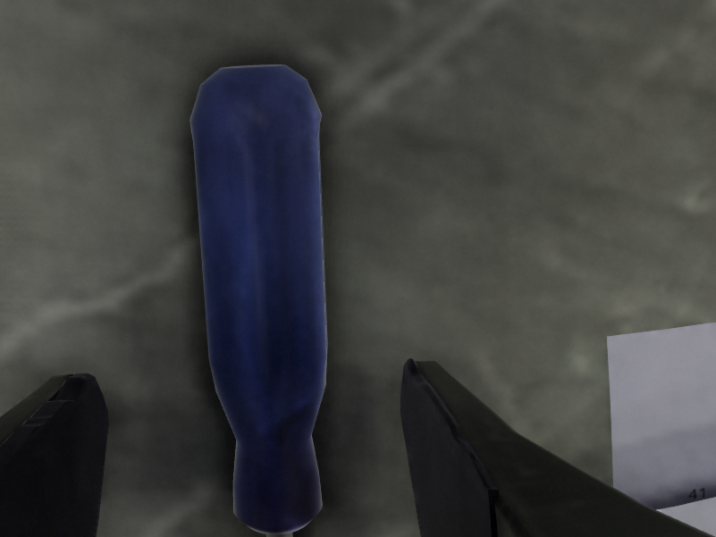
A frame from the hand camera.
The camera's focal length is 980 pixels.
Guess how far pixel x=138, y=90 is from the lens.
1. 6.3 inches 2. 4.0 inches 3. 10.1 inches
1
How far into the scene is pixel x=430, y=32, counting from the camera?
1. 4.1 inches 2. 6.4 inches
2
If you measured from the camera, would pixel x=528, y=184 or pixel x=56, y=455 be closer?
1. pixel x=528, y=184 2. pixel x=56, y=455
2
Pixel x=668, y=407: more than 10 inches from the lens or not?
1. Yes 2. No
2
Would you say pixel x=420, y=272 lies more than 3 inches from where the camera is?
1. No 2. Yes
2
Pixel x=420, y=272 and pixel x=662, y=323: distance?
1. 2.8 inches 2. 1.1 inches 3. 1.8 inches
3
